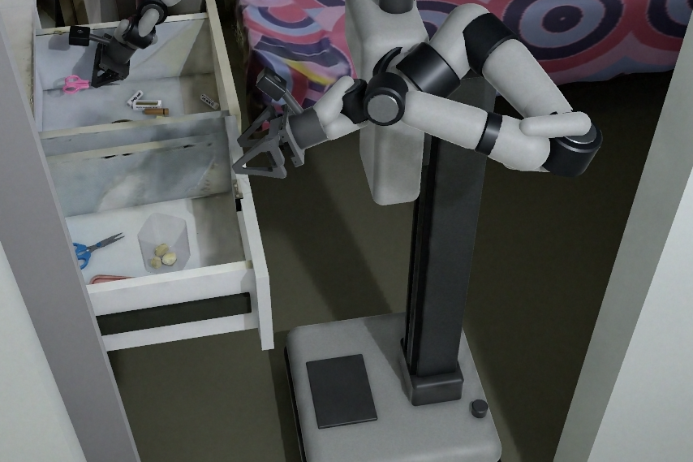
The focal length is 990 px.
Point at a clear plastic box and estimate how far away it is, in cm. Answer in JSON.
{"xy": [174, 232], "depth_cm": 188.5}
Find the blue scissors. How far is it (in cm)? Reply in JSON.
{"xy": [109, 241], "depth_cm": 193.3}
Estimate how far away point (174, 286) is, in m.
1.68
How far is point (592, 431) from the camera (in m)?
2.06
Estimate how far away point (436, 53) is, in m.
1.57
